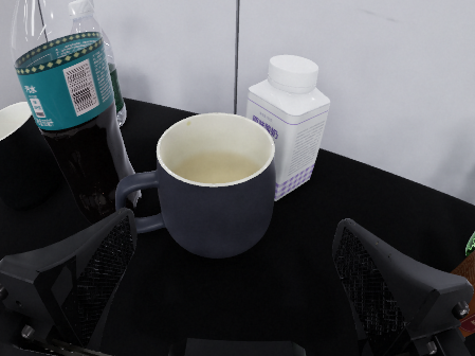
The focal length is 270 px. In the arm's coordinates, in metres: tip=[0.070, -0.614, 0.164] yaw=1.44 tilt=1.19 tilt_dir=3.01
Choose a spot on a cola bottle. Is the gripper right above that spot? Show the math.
Cola bottle: pixel (42, 38)
Going straight down, the gripper lands at: (231, 295)
Error right in the image ≈ -0.106 m
Error up in the image ≈ 0.051 m
Image right, in the arm's axes = (cos(yaw), sin(yaw)) = (cos(1.44), sin(1.44)) = (0.130, 0.991)
Image up, in the arm's axes = (-sin(yaw), cos(yaw)) = (-0.991, 0.130)
Move = error right × image right + error up × image up = -0.106 × (0.130, 0.991) + 0.051 × (-0.991, 0.130) = (-0.064, -0.098) m
Goal = tip + move = (0.070, -0.614) + (-0.064, -0.098) = (0.006, -0.712) m
Length of the move = √((-0.064)² + (-0.098)²) = 0.117 m
Lined up (within 0.02 m)? 0.117 ≥ 0.02, so no
